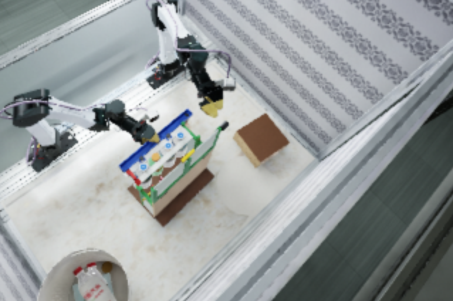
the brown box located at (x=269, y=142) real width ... 0.2 m
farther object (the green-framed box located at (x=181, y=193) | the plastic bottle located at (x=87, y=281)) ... The green-framed box
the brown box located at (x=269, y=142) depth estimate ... 1.5 m
